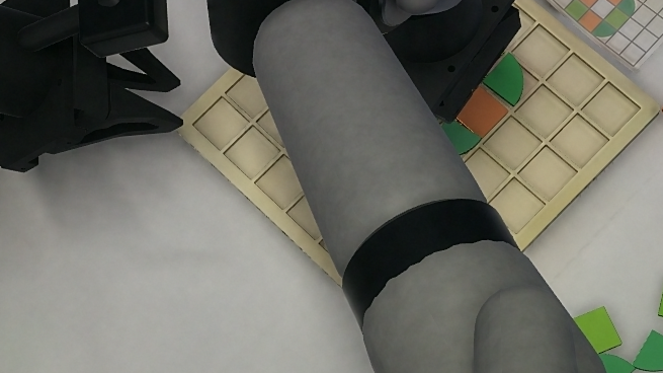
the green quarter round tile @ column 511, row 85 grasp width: 0.024 meters
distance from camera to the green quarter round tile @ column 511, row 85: 0.904 meters
